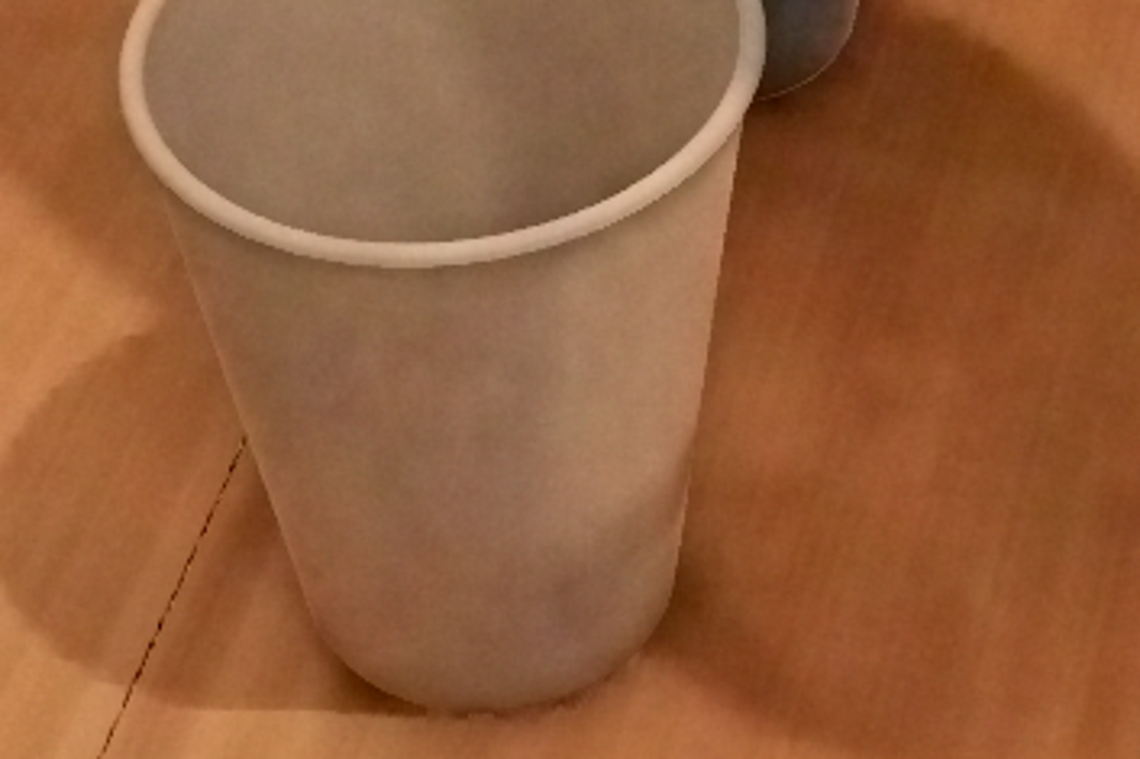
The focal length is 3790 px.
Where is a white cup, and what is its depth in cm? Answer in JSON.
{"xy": [486, 137], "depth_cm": 59.3}
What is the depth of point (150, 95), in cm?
53.7
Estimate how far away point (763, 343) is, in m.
0.648
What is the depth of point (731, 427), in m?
0.633
